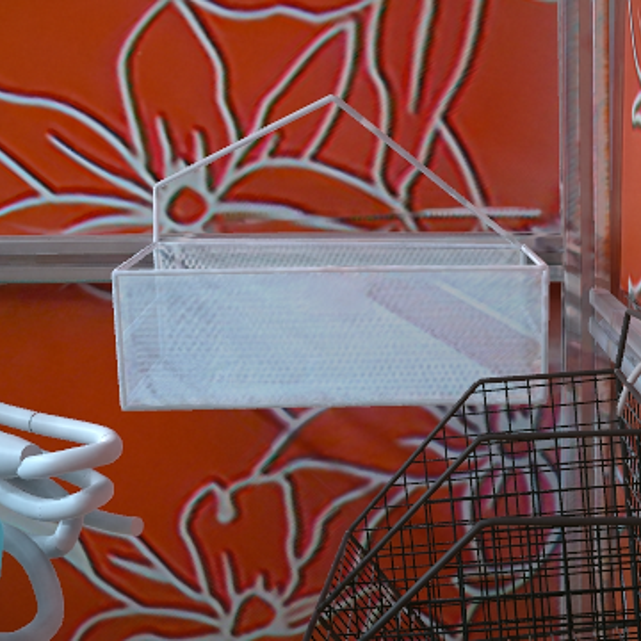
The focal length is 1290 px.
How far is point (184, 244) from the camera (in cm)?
86.7
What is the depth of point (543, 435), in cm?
49.3
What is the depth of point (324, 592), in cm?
53.4
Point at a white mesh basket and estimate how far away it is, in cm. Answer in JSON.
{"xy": [380, 310], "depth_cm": 73.8}
